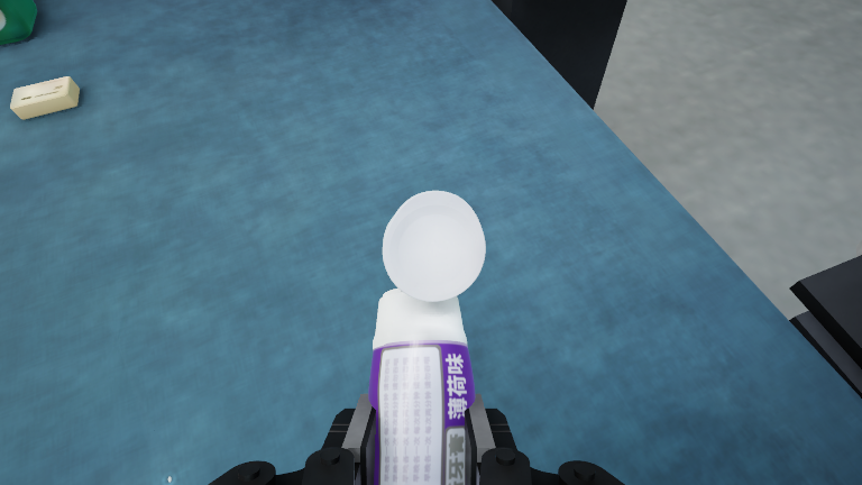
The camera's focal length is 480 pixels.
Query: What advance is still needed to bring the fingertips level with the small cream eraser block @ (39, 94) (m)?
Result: 0.241 m
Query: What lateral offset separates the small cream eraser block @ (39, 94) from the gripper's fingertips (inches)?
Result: 12.1 in to the left
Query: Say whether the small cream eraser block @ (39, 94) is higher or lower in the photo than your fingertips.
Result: higher
